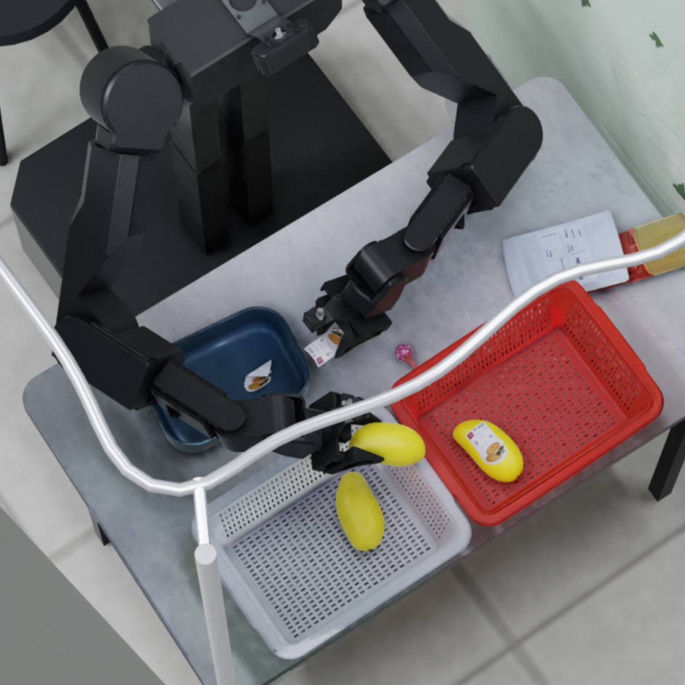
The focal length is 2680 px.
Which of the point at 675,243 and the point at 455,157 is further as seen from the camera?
the point at 455,157

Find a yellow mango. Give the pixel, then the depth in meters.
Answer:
[401, 449], 3.890 meters

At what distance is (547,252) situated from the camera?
4187 millimetres

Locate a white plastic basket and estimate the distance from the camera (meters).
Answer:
[236,580], 3.914 meters

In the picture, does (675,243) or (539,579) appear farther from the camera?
(539,579)

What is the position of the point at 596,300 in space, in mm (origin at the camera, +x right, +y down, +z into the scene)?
(395, -66, 4182)

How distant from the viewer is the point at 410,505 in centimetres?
405.9

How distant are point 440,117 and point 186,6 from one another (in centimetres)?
137.4

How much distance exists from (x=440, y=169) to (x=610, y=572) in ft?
3.669

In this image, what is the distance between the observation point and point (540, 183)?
4.250 meters

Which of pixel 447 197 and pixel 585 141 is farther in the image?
pixel 585 141

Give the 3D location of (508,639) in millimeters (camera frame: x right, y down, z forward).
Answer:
(294, 527, 4752)

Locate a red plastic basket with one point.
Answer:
(412, 418)

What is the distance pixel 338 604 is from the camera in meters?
4.008

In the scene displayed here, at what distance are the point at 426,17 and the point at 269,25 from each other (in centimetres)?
27.1

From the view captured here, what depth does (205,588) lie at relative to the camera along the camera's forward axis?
3022 millimetres

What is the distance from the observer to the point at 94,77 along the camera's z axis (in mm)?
3780

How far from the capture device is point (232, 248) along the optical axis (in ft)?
15.546

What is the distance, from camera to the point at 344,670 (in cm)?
473.2

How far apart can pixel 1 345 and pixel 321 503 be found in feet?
3.555
